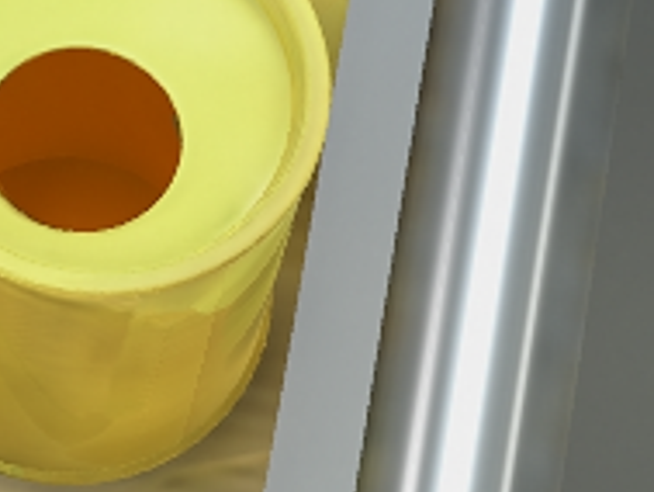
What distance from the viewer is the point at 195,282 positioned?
4.110 feet

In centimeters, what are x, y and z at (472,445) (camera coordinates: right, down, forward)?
(1.3, 1.7, 52.6)

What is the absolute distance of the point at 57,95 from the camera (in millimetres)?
1348

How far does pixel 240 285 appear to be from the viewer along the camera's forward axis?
1.276 m

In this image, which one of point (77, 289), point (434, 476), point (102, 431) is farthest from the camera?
point (102, 431)

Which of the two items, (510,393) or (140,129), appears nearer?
(510,393)

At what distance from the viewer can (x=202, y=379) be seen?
132.0cm

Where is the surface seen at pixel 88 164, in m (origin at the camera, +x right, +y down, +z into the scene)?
(-0.054, -0.019, 1.377)

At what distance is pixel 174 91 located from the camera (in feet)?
4.161

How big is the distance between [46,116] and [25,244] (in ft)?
0.357

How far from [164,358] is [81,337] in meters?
0.028

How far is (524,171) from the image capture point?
1.759 ft

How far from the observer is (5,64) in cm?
126.7

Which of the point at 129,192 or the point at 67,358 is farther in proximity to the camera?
the point at 129,192

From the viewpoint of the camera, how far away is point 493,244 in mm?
533

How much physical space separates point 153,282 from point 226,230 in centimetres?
2.3
